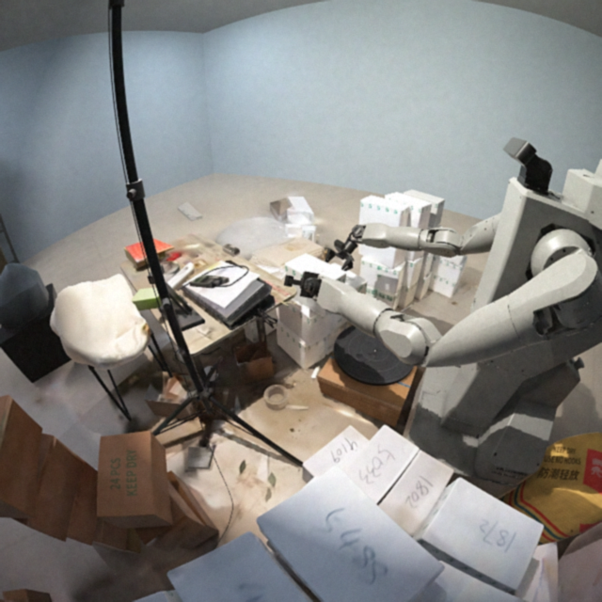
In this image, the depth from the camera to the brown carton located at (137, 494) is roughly 56.6cm.
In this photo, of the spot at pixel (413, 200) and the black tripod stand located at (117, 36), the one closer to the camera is the black tripod stand located at (117, 36).
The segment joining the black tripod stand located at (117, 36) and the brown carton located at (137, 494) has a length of 109.9cm.
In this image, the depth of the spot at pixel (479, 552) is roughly 43.8cm.
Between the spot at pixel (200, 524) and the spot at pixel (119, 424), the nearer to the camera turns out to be the spot at pixel (200, 524).
